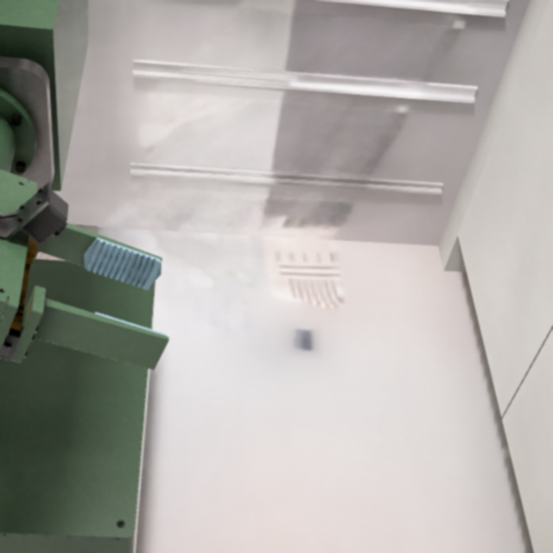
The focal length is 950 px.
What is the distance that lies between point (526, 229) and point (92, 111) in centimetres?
83.6

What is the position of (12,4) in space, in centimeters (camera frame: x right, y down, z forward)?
(-24.1, -24.8, 87.2)

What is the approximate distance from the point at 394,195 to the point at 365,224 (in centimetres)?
10.1

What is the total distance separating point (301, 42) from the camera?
1.728 m

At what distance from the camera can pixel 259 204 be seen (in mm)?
2030

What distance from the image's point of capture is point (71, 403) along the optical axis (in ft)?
4.818

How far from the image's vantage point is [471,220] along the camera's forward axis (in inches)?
76.07

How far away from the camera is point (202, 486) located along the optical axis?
1.679m

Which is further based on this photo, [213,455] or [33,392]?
[213,455]

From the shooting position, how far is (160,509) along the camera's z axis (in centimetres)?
164.0

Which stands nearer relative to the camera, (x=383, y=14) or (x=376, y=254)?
(x=383, y=14)

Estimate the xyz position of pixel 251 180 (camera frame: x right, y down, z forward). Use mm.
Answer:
(-51, -198, 1960)

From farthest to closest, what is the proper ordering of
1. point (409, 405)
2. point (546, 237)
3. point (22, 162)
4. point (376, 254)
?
point (376, 254), point (409, 405), point (546, 237), point (22, 162)

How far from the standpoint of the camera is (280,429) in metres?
1.779

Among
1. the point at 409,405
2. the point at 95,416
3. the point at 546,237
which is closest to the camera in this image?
the point at 95,416

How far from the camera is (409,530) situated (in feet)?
5.497

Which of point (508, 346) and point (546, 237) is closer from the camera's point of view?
point (546, 237)

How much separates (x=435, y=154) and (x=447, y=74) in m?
0.198

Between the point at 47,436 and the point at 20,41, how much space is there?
2.394ft

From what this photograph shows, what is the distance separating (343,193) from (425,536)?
72.8cm

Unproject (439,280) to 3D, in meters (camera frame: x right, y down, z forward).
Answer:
(0.356, 0.008, 2.085)

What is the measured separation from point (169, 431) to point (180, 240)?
48.1 centimetres

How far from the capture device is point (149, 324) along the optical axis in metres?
1.590
